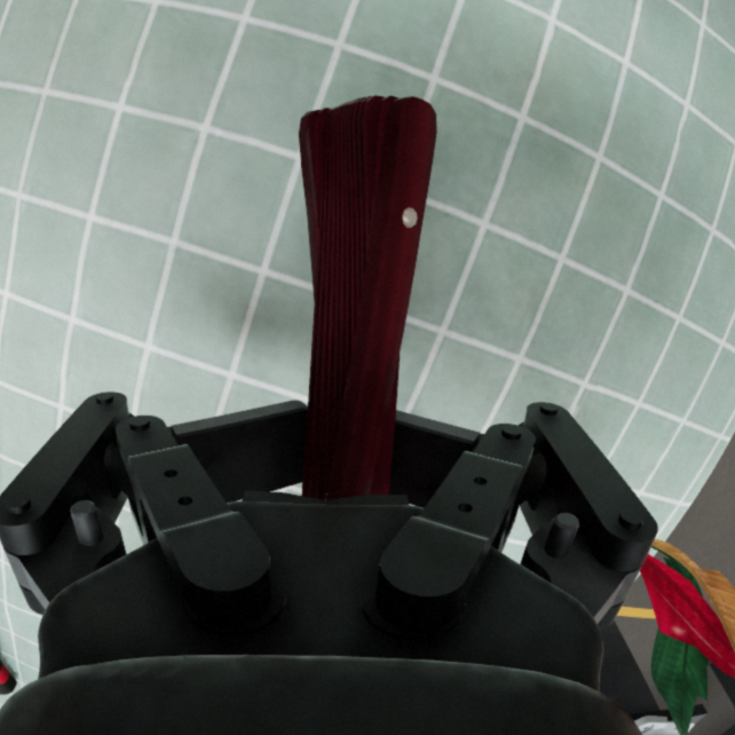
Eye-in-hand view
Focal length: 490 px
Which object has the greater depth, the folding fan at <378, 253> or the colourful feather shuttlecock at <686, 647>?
colourful feather shuttlecock

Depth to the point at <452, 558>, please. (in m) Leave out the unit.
0.063

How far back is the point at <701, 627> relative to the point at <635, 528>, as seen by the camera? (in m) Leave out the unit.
0.054

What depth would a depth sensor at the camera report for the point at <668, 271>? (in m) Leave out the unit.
0.199

